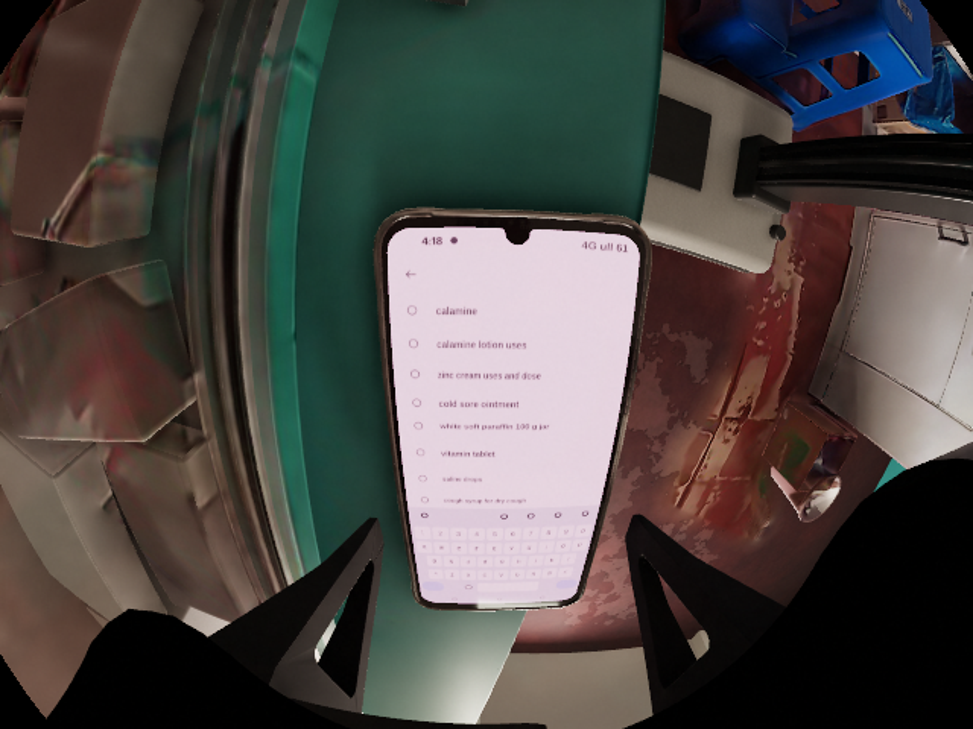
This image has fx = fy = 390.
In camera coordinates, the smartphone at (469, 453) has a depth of twelve centimetres.
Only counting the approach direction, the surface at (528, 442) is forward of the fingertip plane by one centimetre.
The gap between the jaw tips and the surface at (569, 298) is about eight centimetres.
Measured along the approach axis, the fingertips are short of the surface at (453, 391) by one centimetre.
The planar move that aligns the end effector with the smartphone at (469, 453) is one centimetre to the left and three centimetres up.
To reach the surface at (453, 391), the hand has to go left.
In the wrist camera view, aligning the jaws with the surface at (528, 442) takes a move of one centimetre to the right and three centimetres up.
